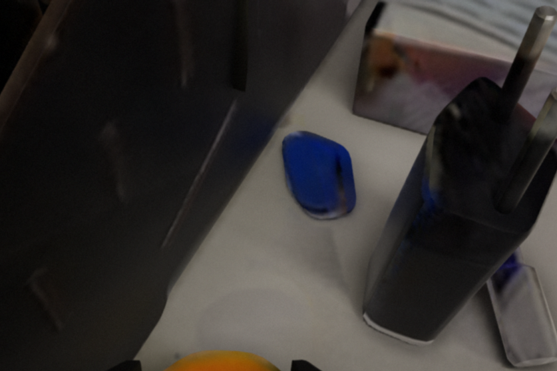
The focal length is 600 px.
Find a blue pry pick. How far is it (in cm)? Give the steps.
Pixel: (311, 185)
Endpoints: (286, 178), (352, 169)
Size in the image = √((352 - 286)² + (178 - 169)²) = 67 px
True size ≈ 2.1 cm
Distance from the camera = focal length × true size / size in the image = 600 × 2.1 / 67 = 18.8 cm
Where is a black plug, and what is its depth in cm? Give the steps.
Pixel: (494, 154)
Endpoints: (421, 147), (543, 206)
Size in the image = √((543 - 421)² + (206 - 147)²) = 136 px
True size ≈ 2.6 cm
Distance from the camera = focal length × true size / size in the image = 600 × 2.6 / 136 = 11.5 cm
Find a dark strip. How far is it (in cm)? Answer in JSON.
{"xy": [242, 70], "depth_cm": 13.7}
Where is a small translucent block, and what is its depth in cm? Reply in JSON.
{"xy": [518, 316], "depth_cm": 14.6}
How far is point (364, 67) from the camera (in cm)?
19.0
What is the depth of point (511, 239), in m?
0.109
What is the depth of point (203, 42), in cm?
11.7
